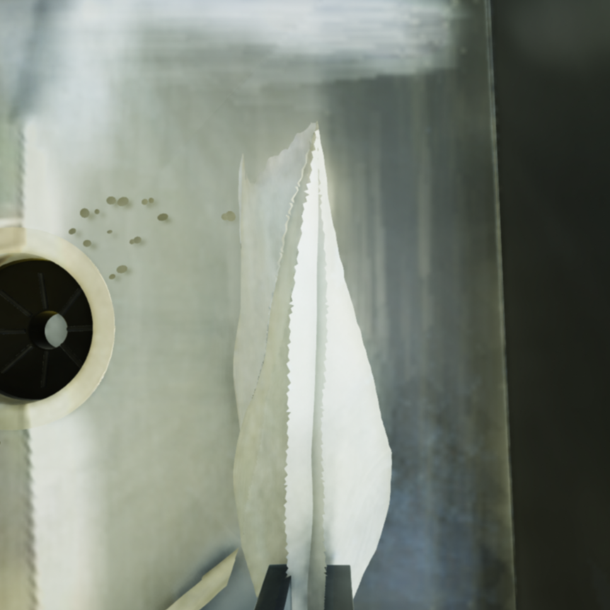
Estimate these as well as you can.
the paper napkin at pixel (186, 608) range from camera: 22 centimeters
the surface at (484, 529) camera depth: 24 centimeters
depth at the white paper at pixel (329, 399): 13 centimeters
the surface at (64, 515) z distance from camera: 25 centimeters
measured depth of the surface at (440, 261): 25 centimeters
